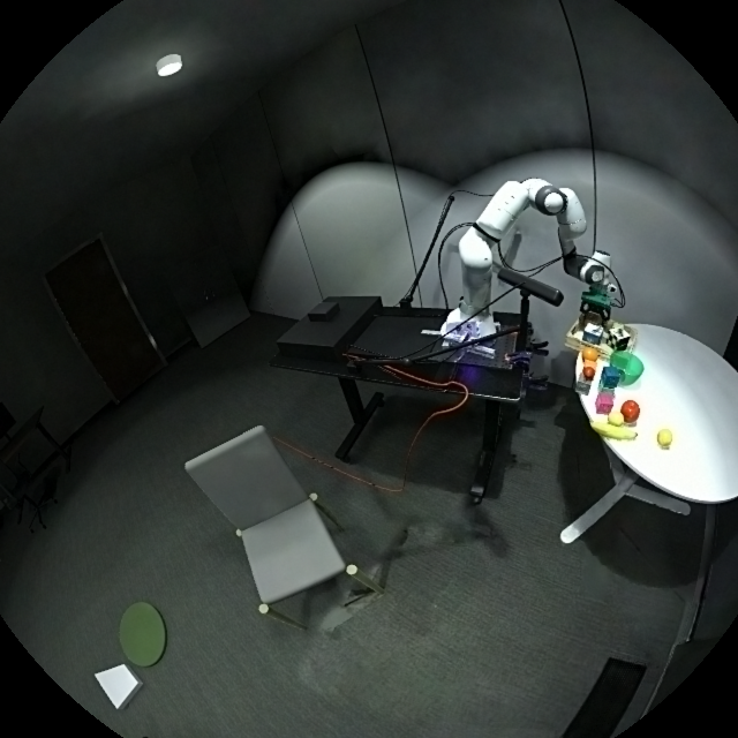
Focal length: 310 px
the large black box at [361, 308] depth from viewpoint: 1.50 meters
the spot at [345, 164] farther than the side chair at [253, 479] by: 0.87 meters
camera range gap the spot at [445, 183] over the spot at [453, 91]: 0.44 meters
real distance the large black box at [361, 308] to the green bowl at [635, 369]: 1.28 meters
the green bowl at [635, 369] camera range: 0.86 meters
